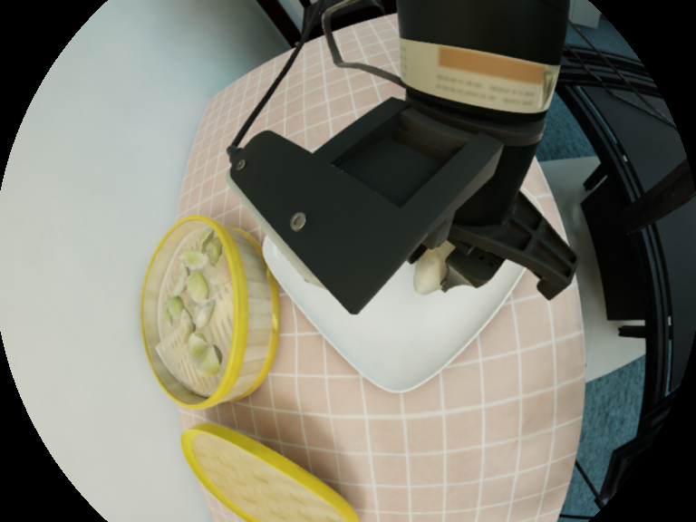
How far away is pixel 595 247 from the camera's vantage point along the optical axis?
19.44 inches

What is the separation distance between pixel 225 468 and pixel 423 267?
35.9cm

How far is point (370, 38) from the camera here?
33.7cm

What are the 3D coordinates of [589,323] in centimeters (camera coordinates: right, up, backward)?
(74.8, -19.5, -47.4)

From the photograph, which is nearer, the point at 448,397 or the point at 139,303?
the point at 448,397

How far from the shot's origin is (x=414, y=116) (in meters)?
0.069

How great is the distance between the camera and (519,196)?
0.103 metres

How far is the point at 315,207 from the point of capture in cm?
6.5

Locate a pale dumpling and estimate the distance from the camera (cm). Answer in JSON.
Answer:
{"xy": [185, 331], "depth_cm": 26.6}

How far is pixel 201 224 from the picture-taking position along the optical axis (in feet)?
0.988

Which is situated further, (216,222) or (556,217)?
(216,222)

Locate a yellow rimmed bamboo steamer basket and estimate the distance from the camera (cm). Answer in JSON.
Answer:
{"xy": [256, 350], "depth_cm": 23.4}

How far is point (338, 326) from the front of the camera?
23.6cm

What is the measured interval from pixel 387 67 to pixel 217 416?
606 millimetres

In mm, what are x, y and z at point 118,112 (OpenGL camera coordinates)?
(-451, 291, -261)

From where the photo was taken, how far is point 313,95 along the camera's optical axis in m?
0.341

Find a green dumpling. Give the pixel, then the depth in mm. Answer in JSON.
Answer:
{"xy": [202, 289], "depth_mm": 273}

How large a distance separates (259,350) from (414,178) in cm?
24.1

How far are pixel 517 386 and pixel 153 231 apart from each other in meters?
0.590

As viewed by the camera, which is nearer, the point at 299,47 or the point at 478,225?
the point at 478,225
